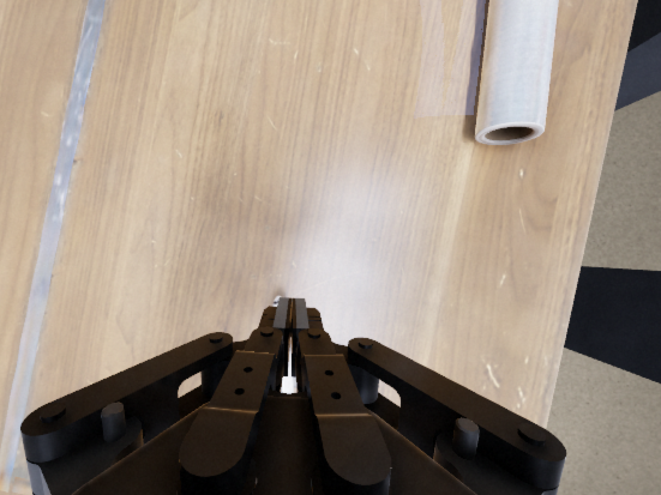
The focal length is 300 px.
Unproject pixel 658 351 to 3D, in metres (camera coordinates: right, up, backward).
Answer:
(0.400, -0.131, -0.444)

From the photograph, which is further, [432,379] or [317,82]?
[317,82]

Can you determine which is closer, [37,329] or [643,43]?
[37,329]

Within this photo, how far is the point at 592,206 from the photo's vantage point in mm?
289

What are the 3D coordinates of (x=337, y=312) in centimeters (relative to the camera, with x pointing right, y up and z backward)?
(0.2, -5.7, -26.5)

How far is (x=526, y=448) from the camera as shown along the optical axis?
72 millimetres

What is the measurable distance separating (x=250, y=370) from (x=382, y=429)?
3.6 centimetres

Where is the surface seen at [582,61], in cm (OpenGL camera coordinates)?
(20.7, 15.9, -28.9)

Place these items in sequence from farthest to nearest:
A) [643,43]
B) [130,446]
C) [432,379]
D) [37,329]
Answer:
[643,43] > [37,329] > [432,379] > [130,446]

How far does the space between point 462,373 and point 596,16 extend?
326 millimetres

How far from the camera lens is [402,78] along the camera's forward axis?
272 mm

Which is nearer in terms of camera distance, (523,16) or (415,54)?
(523,16)

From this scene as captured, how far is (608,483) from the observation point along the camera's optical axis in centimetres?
125.0

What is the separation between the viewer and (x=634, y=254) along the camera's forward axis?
1264 mm

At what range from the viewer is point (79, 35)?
23.9 cm

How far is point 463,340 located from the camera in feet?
0.908

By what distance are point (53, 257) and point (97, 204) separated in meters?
0.065

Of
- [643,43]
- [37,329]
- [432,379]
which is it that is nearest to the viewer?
[432,379]

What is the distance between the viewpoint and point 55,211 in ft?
0.773

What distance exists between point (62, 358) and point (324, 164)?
11.76 inches

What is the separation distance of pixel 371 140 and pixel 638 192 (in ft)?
4.778

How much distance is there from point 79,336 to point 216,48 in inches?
11.49

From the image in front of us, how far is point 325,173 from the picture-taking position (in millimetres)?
264
